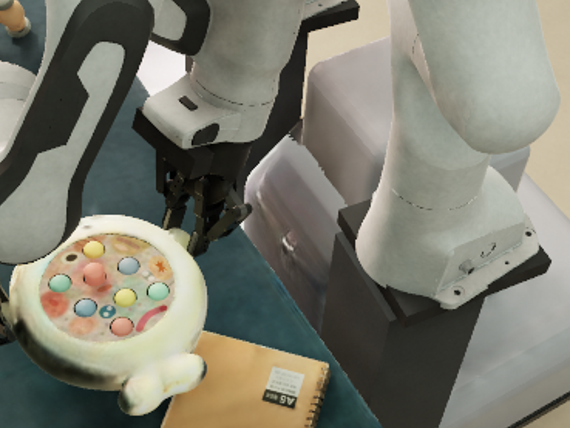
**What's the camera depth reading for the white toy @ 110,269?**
110.0cm

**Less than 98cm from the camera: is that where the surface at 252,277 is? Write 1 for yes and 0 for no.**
0

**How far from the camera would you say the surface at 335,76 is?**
140.8cm

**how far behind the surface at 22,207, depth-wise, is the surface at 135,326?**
26.2cm

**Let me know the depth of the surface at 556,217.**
181.6cm

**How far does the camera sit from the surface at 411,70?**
102.4cm

